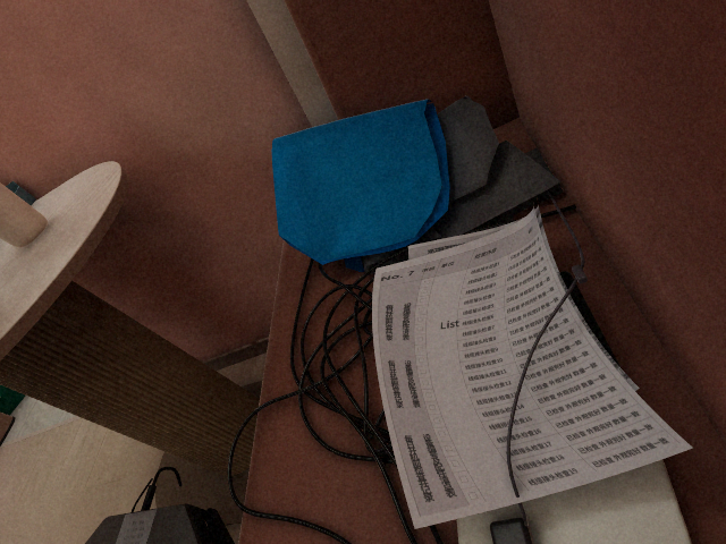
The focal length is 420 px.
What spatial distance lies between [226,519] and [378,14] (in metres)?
1.19

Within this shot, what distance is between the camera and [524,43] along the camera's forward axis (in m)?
0.51

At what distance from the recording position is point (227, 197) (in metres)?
0.96

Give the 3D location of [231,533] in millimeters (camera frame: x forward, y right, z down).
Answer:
(1056, -331, 661)

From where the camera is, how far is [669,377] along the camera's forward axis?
41.0 centimetres

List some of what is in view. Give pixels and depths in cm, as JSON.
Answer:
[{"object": "cup", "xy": [3, 204], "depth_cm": 65.8}, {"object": "black cables", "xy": [377, 428], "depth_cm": 52.2}, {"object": "white paper", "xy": [418, 251], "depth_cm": 55.5}, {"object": "blue cloth bag", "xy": [339, 196], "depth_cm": 70.8}]

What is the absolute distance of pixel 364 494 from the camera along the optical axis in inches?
19.18

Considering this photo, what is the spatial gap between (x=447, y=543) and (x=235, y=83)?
0.79m

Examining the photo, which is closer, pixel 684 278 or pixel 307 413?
pixel 684 278

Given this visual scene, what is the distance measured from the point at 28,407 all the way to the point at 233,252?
173.7cm

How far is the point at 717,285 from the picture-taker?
261 millimetres

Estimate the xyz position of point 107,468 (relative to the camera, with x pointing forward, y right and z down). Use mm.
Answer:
(1449, -889, 684)

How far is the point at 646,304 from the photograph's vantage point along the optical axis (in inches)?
16.93

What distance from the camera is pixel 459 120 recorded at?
65.9cm

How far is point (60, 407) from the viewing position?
0.85 meters

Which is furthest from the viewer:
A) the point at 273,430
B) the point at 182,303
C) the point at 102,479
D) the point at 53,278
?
the point at 102,479

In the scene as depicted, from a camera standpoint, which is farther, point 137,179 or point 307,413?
point 137,179

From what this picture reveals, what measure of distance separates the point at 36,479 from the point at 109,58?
1687 millimetres
